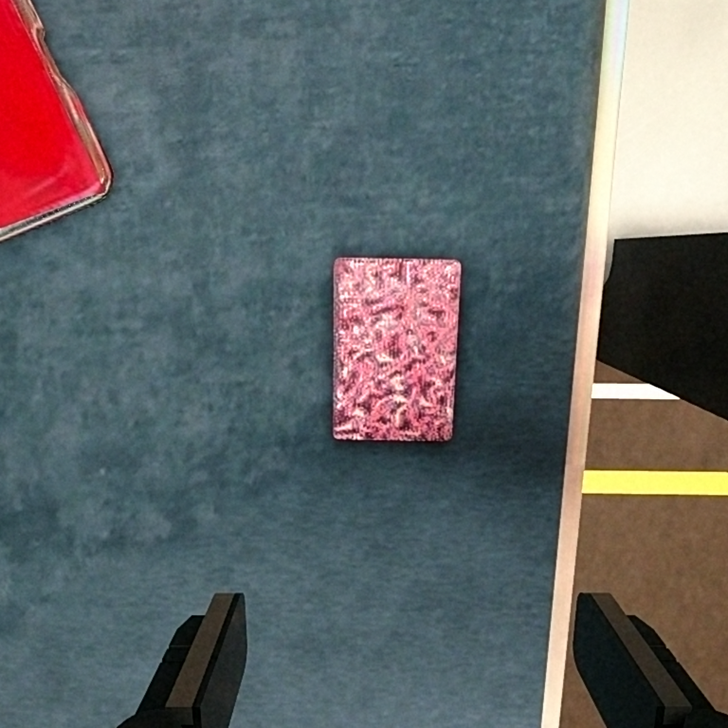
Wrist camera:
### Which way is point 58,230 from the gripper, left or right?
left

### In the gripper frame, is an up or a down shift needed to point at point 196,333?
up

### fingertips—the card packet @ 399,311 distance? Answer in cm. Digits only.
14.0

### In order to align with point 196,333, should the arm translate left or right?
left

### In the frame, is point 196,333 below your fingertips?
Nope

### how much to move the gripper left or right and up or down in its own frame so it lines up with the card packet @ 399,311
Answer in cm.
right 0.5; up 6.7

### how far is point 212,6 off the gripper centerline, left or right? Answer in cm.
left 7.8

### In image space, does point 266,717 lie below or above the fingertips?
Below

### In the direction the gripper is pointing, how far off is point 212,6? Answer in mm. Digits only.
131

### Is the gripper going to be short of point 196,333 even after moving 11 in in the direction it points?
Nope

